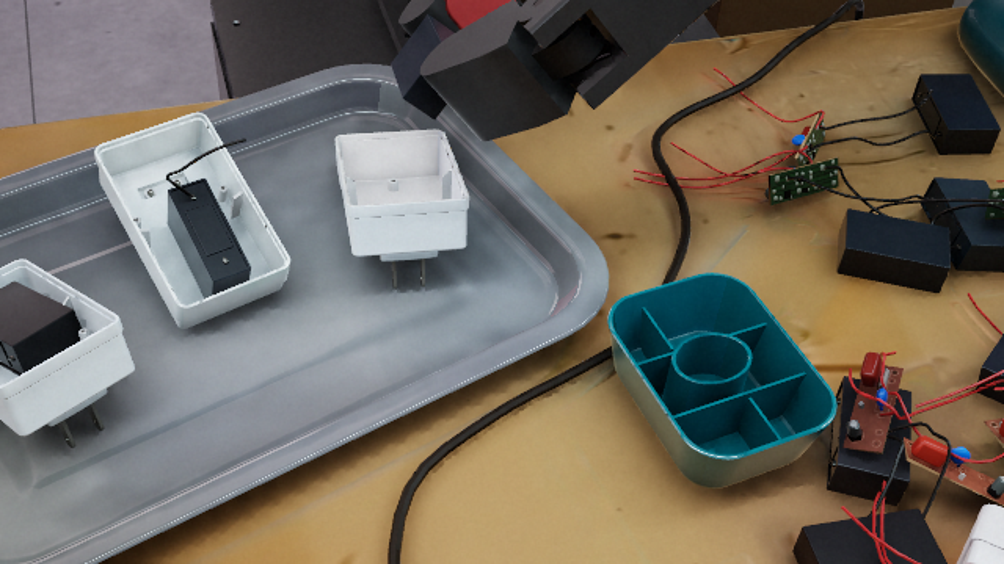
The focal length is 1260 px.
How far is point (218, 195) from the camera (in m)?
0.565
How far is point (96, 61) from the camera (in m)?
1.925
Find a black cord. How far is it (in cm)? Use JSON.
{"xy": [402, 506], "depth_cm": 47.8}
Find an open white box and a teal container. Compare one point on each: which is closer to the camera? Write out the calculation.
Open white box: pixel (403, 169), depth: about 61.0 cm
Teal container: pixel (694, 373), depth: about 53.5 cm
Comparison: 53.5 < 61.0
Answer: teal container
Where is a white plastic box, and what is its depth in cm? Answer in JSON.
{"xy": [58, 379], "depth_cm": 46.3}
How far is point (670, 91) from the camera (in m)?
0.681
